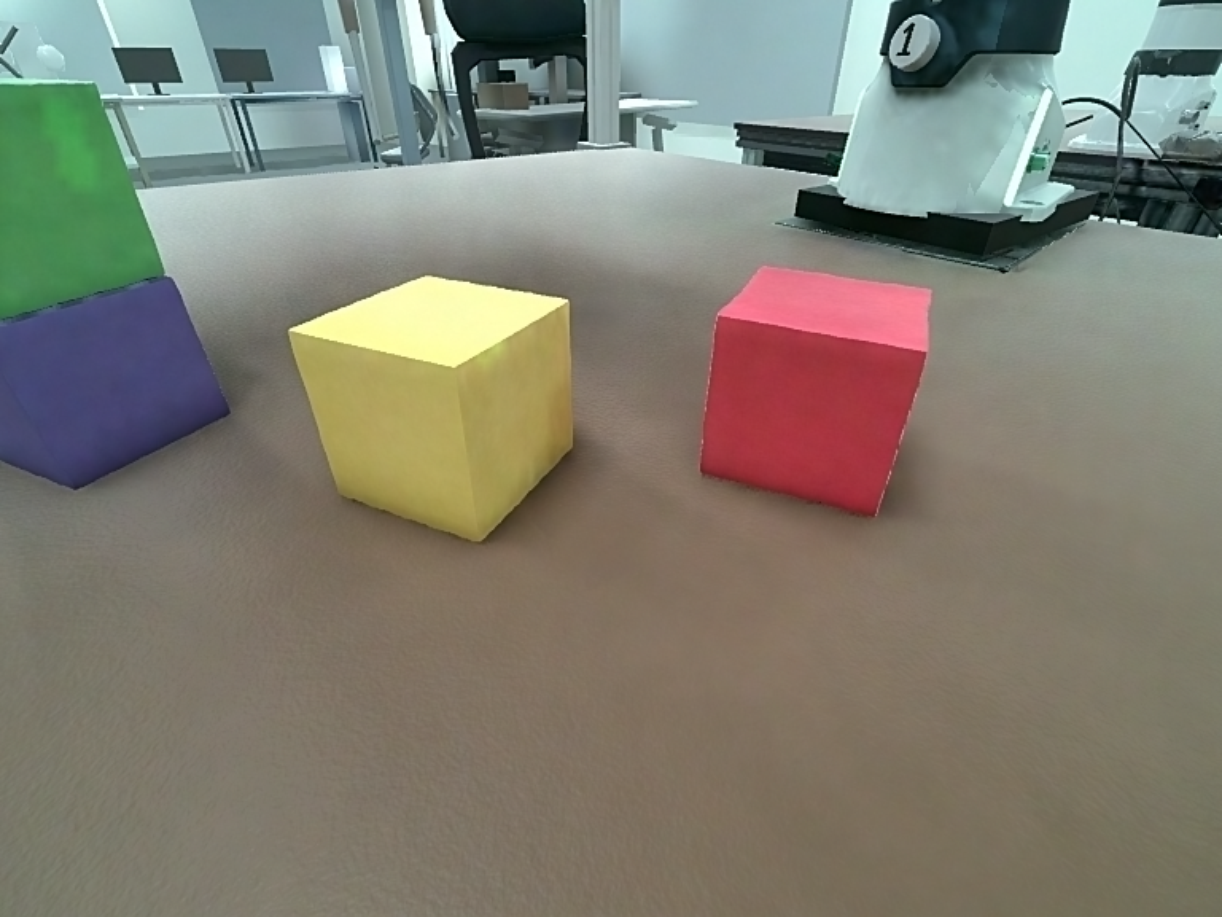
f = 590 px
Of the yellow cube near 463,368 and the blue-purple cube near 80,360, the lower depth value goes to the yellow cube.
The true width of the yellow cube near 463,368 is 8.2 cm.
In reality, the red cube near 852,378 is 5.9 cm wide.
